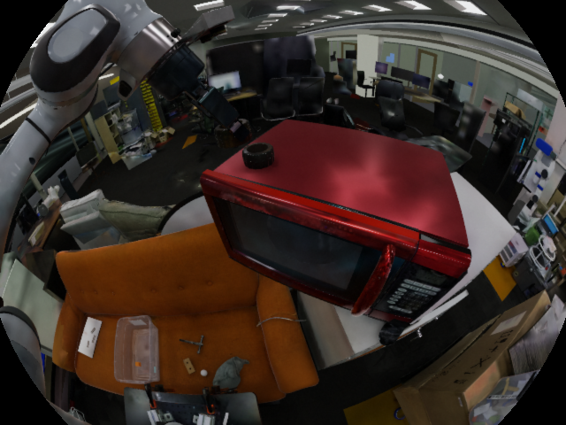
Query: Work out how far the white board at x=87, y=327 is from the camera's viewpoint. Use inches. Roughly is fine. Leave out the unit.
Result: 34
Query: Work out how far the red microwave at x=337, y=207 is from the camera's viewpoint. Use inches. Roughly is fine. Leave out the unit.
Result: 11
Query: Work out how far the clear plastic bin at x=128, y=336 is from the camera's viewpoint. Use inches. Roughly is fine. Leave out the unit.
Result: 34
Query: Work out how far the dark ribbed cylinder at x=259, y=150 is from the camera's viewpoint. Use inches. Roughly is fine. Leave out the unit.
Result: 16
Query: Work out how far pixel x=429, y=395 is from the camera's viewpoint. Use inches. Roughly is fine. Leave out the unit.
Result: 20
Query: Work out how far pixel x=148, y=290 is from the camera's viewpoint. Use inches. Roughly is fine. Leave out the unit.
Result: 36
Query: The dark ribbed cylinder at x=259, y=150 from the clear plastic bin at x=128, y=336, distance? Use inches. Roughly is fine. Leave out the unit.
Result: 53
